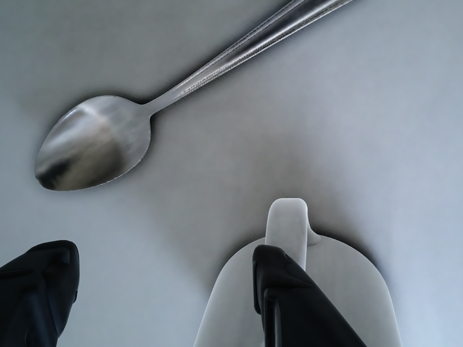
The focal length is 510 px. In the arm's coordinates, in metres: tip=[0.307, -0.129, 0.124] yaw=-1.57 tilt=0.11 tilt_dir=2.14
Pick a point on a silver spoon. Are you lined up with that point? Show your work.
Silver spoon: at (83, 137)
Spot straight below the gripper: (257, 69)
Gap right in the image: about -0.069 m
Gap up in the image: about -0.028 m
Image right, in the arm's axes = (cos(yaw), sin(yaw)) = (cos(-1.57), sin(-1.57)) = (0.001, -1.000)
Image up, in the arm's axes = (-sin(yaw), cos(yaw)) = (1.000, 0.001)
Move = gap right * image right + gap up * image up = -0.069 * (0.001, -1.000) + (-0.028) * (1.000, 0.001) = (-0.028, 0.069) m
Goal = tip + move = (0.307, -0.129) + (-0.028, 0.069) = (0.279, -0.060) m
Length of the move = sqrt((-0.028)^2 + 0.069^2) = 0.074 m
Lined up (within 0.02 m)? 0.074 >= 0.02, so no
